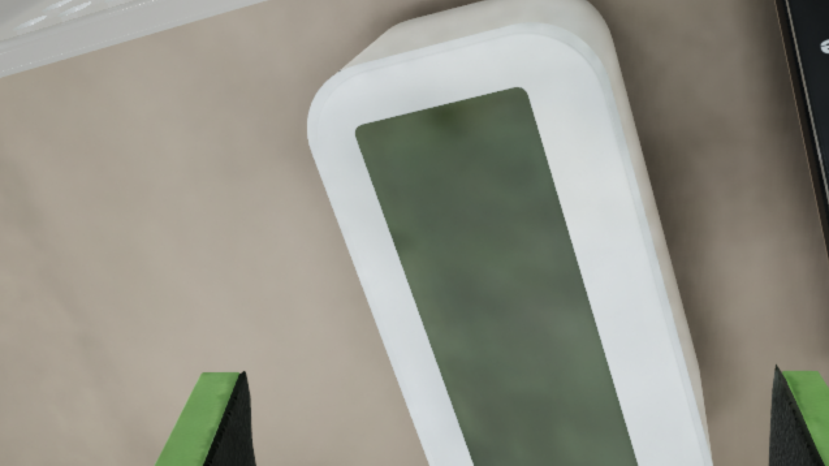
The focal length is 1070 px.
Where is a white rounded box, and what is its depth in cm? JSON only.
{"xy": [517, 340], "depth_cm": 26.1}
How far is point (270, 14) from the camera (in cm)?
28.9
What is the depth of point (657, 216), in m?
0.285
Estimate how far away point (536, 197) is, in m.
0.245
